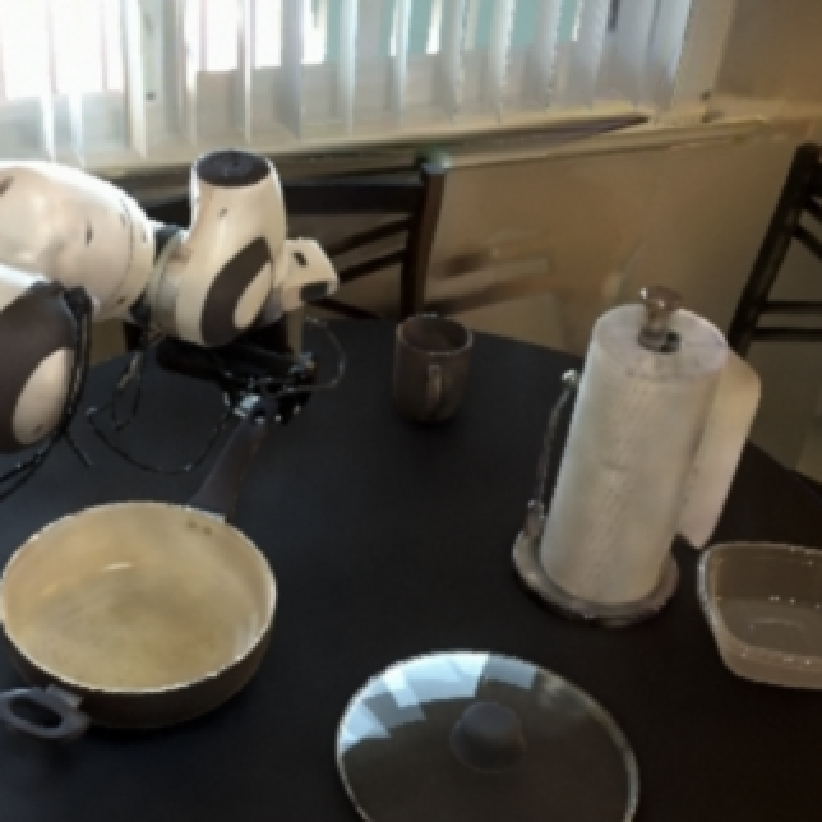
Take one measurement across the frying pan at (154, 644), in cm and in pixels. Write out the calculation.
Physical size ≈ 26.1 cm
Endpoints: (5, 569), (272, 573)
Apparent size = √((272 − 5)² + (573 − 569)²) = 267 px
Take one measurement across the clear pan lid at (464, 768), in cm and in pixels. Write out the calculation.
Physical size ≈ 26.6 cm
Endpoints: (336, 768), (635, 768)
Apparent size = 635 − 336 = 299 px
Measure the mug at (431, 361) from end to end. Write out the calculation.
Physical size ≈ 12.9 cm
Endpoints: (428, 420), (435, 314)
Apparent size = √((435 − 428)² + (420 − 314)²) = 106 px
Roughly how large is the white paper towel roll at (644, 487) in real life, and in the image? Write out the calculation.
Physical size ≈ 30.2 cm
Endpoints: (616, 604), (689, 311)
Apparent size = √((689 − 616)² + (604 − 311)²) = 302 px
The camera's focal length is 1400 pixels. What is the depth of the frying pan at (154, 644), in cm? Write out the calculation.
Distance = focal length × physical size / apparent size = 1400 × 26.1 / 267 = 136.9 cm
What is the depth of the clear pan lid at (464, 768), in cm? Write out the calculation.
Distance = focal length × physical size / apparent size = 1400 × 26.6 / 299 = 124.5 cm
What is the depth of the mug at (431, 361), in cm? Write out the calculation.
Distance = focal length × physical size / apparent size = 1400 × 12.9 / 106 = 170.4 cm
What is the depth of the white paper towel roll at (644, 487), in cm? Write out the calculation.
Distance = focal length × physical size / apparent size = 1400 × 30.2 / 302 = 140.0 cm
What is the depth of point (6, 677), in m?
1.340
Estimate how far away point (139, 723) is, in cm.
126.1
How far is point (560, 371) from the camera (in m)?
1.785
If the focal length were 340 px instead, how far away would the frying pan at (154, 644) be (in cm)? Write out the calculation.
Distance = focal length × physical size / apparent size = 340 × 26.1 / 267 = 33.2 cm
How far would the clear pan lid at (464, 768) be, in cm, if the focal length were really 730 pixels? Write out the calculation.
Distance = focal length × physical size / apparent size = 730 × 26.6 / 299 = 64.9 cm
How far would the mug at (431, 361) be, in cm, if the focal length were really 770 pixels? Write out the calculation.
Distance = focal length × physical size / apparent size = 770 × 12.9 / 106 = 93.7 cm
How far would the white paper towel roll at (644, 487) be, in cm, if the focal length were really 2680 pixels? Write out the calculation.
Distance = focal length × physical size / apparent size = 2680 × 30.2 / 302 = 268.0 cm
